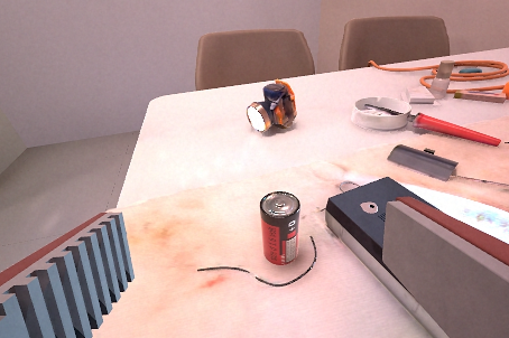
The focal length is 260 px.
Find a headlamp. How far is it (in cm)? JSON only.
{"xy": [272, 105], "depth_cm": 41.4}
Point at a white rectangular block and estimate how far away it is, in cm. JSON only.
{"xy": [425, 95], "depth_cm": 48.5}
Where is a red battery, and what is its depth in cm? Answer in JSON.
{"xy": [287, 227], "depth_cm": 19.6}
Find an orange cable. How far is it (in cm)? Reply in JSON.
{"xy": [460, 76], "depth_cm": 57.2}
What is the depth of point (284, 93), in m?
0.41
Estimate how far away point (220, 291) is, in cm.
20.8
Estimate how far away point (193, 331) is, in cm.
18.5
